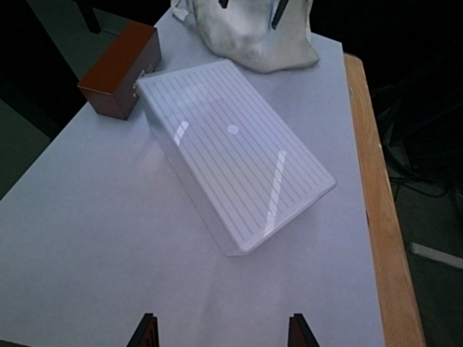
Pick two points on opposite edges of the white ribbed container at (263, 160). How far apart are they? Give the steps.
Actual span ≈ 16.0 cm
Edges: (179, 177), (271, 105)
Span in the image = √((271 − 179)² + (177 − 105)²) = 117 px
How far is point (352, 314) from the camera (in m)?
0.213
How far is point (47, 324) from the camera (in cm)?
16.3
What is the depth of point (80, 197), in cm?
21.4
